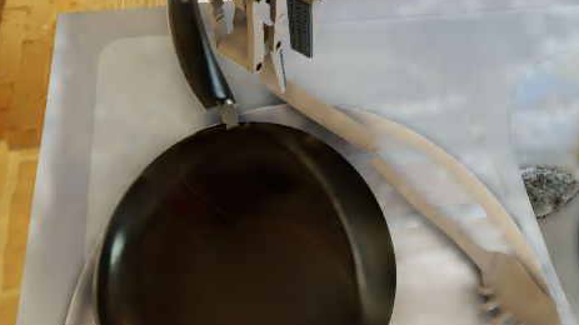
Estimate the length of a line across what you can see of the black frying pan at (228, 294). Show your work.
Physical size: about 20.1 cm
Opposite edges: (129, 188), (395, 254)
Size in pixels = sqrt((395 - 129)^2 + (254 - 188)^2) = 274 px
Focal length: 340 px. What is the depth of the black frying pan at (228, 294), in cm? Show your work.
Depth = focal length * physical size / size in pixels = 340 * 20.1 / 274 = 24.9 cm
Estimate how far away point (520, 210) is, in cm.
29.1
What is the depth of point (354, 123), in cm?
27.9
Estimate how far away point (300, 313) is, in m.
0.240
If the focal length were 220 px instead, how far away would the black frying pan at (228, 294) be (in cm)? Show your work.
Depth = focal length * physical size / size in pixels = 220 * 20.1 / 274 = 16.1 cm
